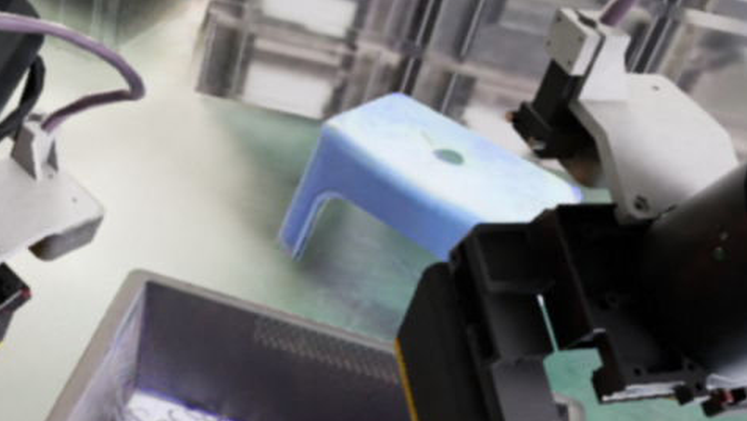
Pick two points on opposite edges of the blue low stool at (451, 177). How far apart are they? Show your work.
Real size ≈ 23.8 cm
Edge pixels: (303, 176), (560, 178)
Apparent size = √((560 - 303)² + (178 - 176)²) = 257 px
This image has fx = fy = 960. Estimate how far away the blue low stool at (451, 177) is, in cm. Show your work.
Depth = focal length · real size / apparent size = 960 · 23.8 / 257 = 88.9 cm
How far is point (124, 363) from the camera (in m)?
0.679
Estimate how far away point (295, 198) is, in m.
0.919
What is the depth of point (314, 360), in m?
0.691
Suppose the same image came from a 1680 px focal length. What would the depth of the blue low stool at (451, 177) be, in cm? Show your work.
Depth = focal length · real size / apparent size = 1680 · 23.8 / 257 = 155.6 cm
